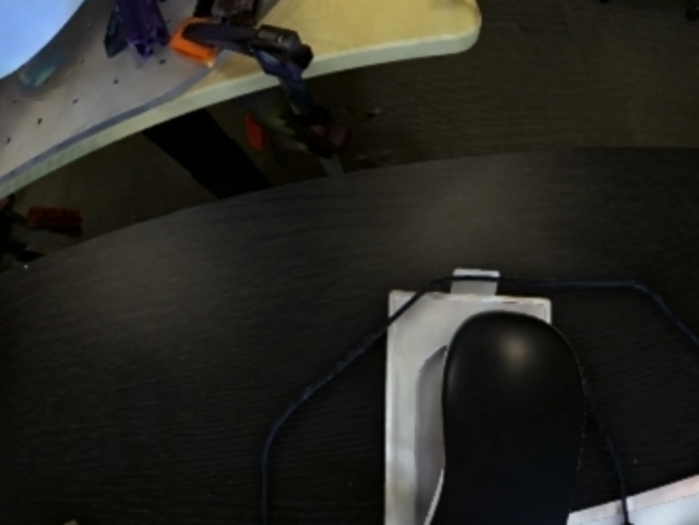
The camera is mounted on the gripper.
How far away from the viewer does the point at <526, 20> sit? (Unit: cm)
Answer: 109.2 cm
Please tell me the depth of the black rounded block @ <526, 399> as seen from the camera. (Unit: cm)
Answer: 18.4 cm
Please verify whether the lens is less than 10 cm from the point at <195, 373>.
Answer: Nope
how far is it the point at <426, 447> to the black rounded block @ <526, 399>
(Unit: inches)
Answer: 3.1 in
